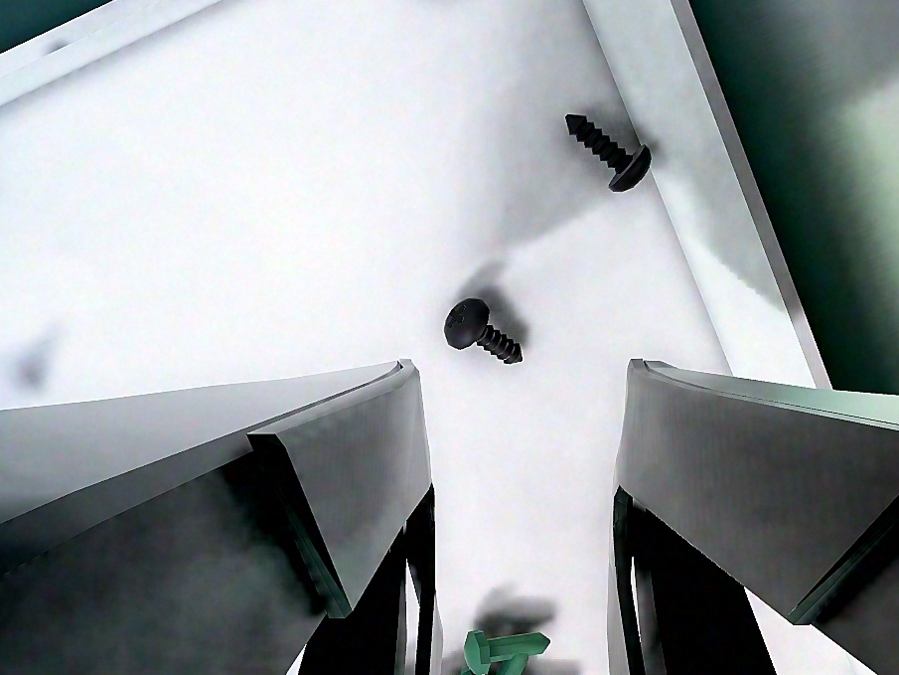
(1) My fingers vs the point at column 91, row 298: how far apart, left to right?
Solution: For the point at column 91, row 298: 1.5 inches left.
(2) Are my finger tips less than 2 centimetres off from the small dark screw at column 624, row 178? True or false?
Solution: False.
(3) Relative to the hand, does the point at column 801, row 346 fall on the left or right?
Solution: Right!
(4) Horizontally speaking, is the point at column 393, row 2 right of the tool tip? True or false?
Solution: False.
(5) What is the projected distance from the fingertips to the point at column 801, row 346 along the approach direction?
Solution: 0.6 inches forward.
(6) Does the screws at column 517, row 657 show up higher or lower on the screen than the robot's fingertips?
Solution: The screws at column 517, row 657 is lower in the image.
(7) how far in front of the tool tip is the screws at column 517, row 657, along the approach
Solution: That'd be 0.7 inches.
